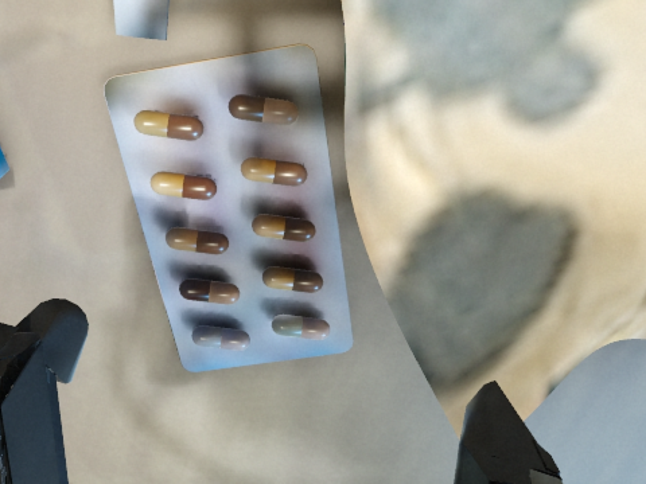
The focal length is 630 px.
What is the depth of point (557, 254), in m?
0.159
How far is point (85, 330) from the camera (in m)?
0.104
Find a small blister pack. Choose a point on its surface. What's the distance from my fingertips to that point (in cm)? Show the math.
Where the fingertips would meet: pixel (272, 409), depth ≈ 12.9 cm
Small blister pack: pixel (221, 229), depth ≈ 17.8 cm
Ahead = object depth - fingertip depth = 17.8 - 12.9 = 4.9 cm
Right of the fingertips ≈ -1.4 cm
Down from the fingertips ≈ -3.8 cm
Total distance = √(ahead² + right² + down²) = √(4.9² + (-1.4)² + (-3.8)²) = 6.4 cm
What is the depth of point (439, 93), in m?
0.138
